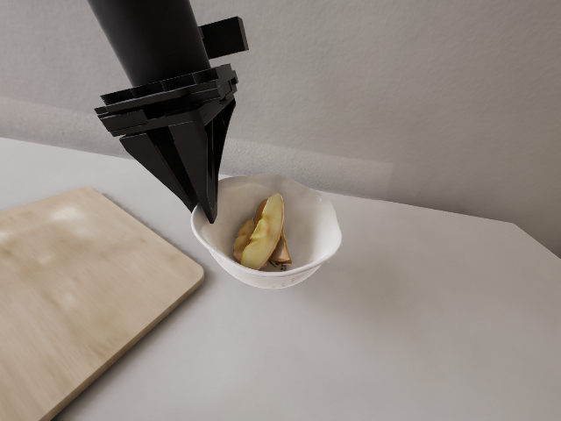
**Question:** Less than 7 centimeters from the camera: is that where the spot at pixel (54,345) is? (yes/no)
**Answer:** No.

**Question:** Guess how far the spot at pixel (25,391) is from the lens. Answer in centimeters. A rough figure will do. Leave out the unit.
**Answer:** 13

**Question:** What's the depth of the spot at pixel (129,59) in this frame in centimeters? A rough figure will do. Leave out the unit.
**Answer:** 13

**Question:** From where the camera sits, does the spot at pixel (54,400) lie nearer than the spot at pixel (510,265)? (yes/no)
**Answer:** Yes.

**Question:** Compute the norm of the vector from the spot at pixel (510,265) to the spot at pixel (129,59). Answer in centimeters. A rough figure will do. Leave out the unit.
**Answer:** 56

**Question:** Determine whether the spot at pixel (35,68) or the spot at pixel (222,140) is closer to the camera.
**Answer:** spot at pixel (222,140)

